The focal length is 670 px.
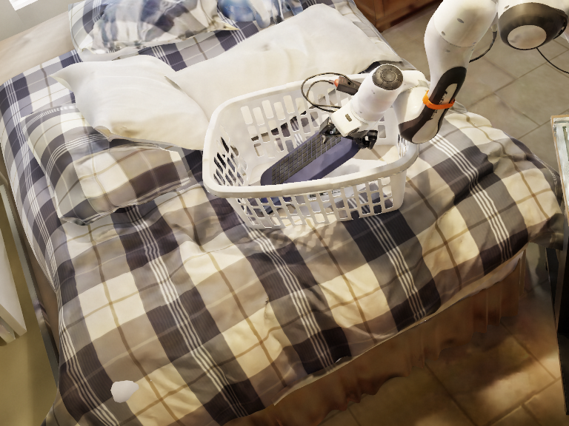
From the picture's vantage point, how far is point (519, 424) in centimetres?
209.5

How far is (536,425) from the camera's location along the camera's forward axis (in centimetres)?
208.3

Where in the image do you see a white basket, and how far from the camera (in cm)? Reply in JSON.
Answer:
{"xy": [231, 118], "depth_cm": 200.8}

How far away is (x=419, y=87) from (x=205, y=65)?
38.59 inches

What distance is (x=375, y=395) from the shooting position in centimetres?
226.8

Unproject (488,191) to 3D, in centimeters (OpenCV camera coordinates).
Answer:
(58.4, -6.2, 190.4)

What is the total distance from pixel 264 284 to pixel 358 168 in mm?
484

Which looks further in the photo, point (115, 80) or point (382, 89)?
point (115, 80)

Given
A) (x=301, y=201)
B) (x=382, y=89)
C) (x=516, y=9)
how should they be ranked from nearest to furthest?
(x=516, y=9) → (x=382, y=89) → (x=301, y=201)

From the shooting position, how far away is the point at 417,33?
352.7 centimetres

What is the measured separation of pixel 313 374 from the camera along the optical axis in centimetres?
192.5

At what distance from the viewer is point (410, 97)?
156.2cm

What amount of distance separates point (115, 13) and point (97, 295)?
131.4 centimetres

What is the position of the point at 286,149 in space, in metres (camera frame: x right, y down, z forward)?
(0.006, -0.203, 2.105)

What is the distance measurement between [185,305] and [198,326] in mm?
72

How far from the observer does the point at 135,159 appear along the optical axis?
2027mm

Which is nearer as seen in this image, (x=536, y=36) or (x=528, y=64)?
(x=536, y=36)

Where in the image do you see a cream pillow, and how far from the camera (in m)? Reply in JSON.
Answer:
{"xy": [164, 110], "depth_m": 2.100}

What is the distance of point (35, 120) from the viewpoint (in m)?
2.371

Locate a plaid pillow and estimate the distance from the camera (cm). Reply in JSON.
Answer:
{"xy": [127, 175], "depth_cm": 199.2}
